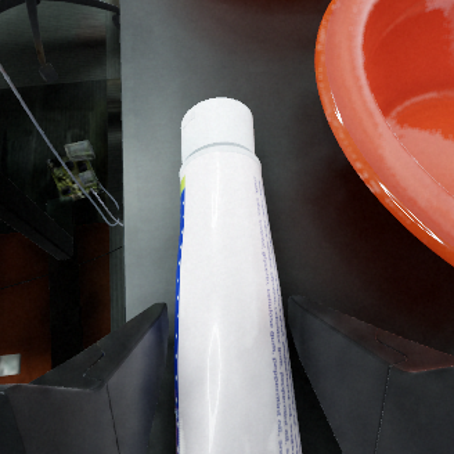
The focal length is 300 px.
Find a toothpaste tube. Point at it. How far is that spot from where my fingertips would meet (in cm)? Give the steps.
Where the fingertips would meet: pixel (227, 314), depth ~ 10.8 cm
Toothpaste tube: pixel (256, 399), depth ~ 7.9 cm
Ahead = object depth - fingertip depth = 7.9 - 10.8 = -2.9 cm
Right of the fingertips ~ 0.6 cm
Down from the fingertips ~ 1.7 cm
Straight-line distance = sqrt(ahead**2 + right**2 + down**2) = sqrt((-2.9)**2 + 0.6**2 + 1.7**2) = 3.4 cm
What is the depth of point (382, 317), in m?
0.118
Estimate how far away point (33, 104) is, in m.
1.104
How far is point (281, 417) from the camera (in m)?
0.083
